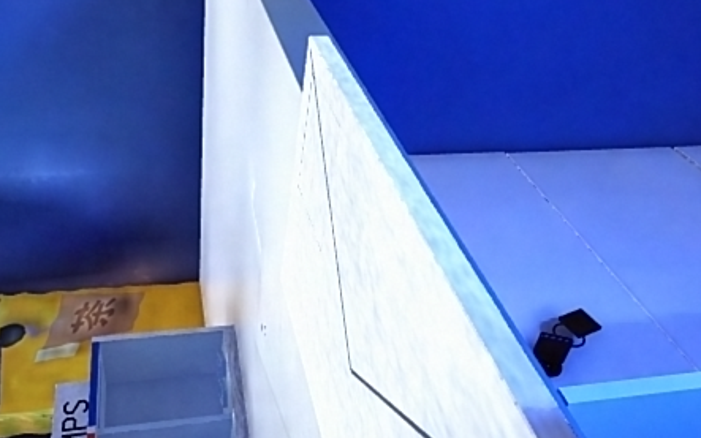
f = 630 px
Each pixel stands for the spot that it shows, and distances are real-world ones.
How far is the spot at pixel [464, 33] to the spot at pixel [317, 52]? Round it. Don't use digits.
Fifty-two centimetres
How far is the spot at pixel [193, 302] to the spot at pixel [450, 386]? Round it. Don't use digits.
Sixty-six centimetres
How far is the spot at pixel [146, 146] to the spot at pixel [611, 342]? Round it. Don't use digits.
Forty-seven centimetres
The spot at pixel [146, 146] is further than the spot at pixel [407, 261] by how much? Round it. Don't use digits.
Fifty-one centimetres
